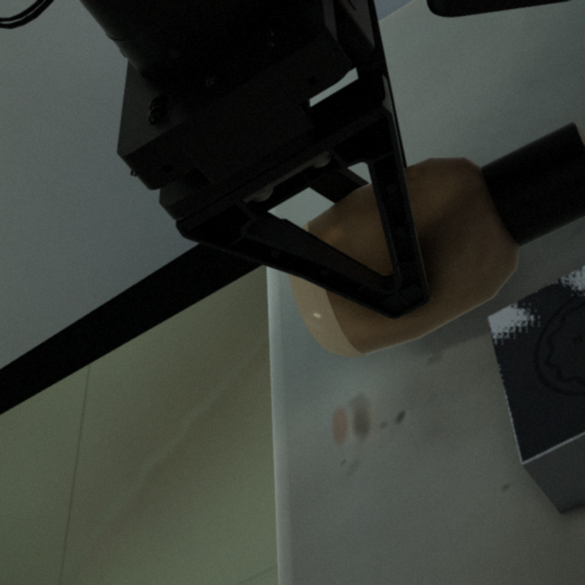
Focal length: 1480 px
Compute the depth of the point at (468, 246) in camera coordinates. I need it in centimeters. 44.0cm
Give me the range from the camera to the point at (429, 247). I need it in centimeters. 44.5cm
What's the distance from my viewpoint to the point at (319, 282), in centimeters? 43.0cm
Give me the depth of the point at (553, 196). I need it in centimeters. 43.7cm
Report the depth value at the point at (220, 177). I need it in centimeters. 38.6cm
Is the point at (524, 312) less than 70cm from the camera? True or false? true
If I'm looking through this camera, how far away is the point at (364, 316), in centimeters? 45.0cm
